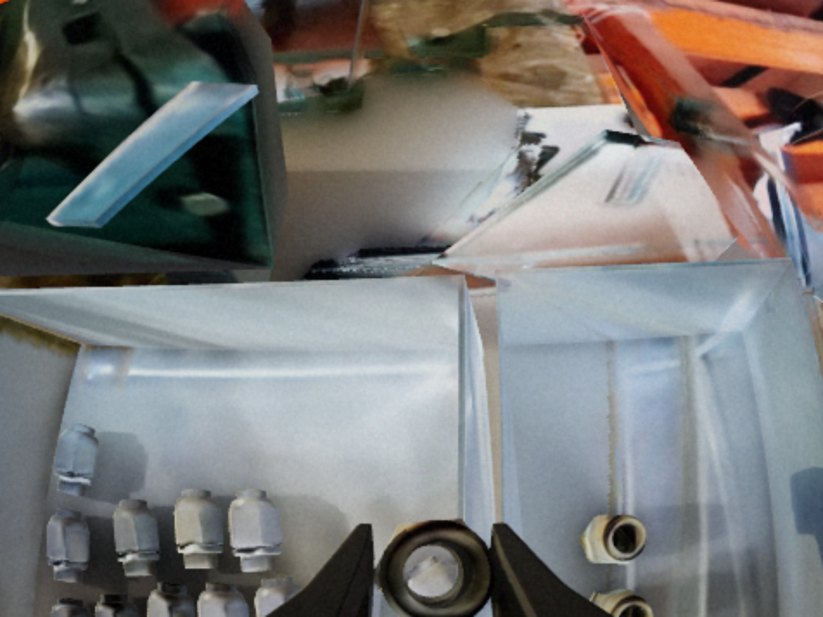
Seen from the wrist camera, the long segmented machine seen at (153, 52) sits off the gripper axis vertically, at 11.7 cm up.
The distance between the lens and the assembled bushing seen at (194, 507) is 24.1 cm.
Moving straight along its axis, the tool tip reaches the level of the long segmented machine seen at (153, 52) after 6.8 cm.
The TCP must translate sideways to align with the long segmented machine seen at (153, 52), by 8.8 cm to the left.
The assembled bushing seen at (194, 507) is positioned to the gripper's left.
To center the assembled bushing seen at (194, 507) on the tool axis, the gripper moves 12.1 cm to the left and 9.7 cm down.
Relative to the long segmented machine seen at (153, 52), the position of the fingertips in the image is lower.
